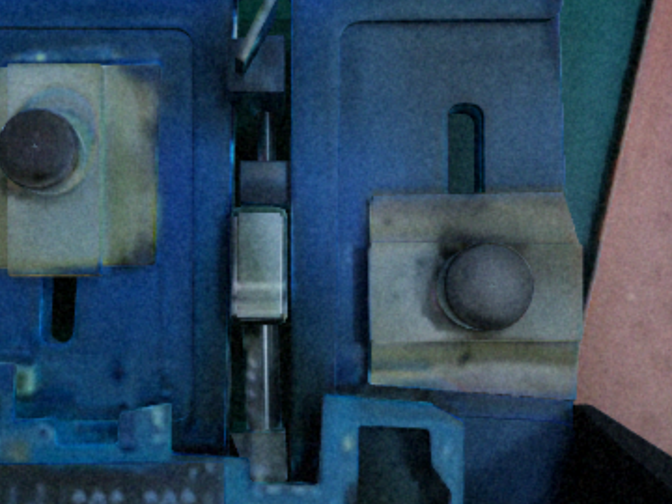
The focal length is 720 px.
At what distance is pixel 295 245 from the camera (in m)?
0.106

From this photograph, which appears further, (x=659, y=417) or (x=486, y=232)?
(x=659, y=417)

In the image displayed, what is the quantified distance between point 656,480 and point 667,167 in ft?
0.229

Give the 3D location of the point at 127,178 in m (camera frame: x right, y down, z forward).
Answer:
(-0.031, -0.011, 0.104)

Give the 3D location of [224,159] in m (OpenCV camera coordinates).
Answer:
(-0.017, -0.014, 0.106)

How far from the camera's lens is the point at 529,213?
0.108 m

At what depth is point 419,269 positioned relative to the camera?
10.3cm

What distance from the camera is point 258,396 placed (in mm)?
98

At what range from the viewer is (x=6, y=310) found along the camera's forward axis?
0.102 m

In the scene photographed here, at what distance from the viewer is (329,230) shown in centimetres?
10.7

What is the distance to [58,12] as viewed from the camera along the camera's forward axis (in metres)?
0.106

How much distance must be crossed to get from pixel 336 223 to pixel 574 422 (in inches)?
1.74

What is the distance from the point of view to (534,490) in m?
0.105

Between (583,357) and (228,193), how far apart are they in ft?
0.229

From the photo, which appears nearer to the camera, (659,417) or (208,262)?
(208,262)

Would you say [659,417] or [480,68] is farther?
[659,417]

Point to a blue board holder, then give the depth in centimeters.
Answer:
[86,94], 10.2 centimeters

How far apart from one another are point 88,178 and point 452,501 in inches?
2.63
